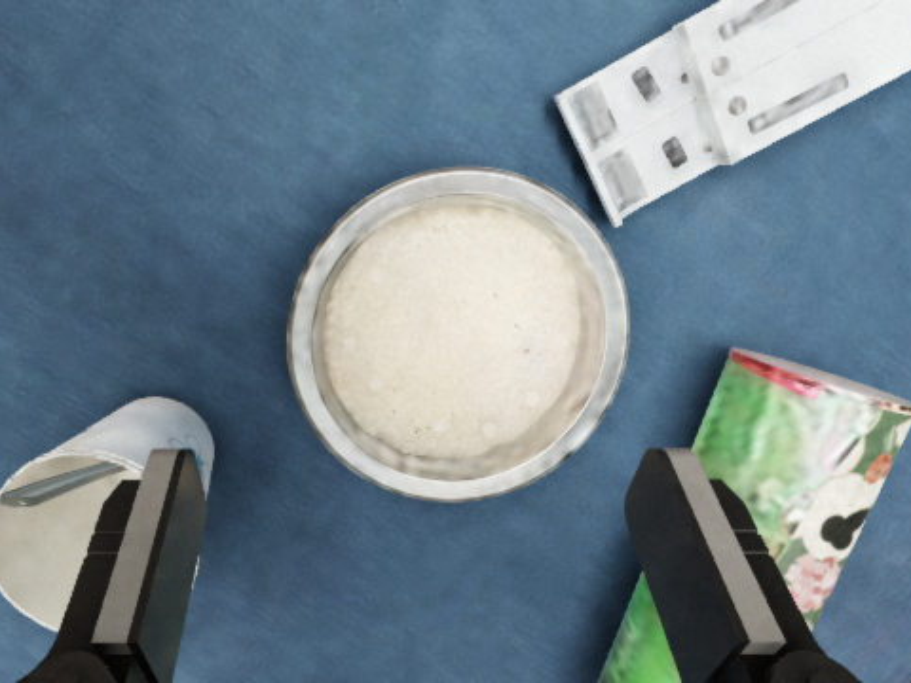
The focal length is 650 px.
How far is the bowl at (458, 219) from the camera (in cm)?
25.7
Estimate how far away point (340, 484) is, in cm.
31.2
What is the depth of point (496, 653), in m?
0.34
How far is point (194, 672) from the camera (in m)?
0.33
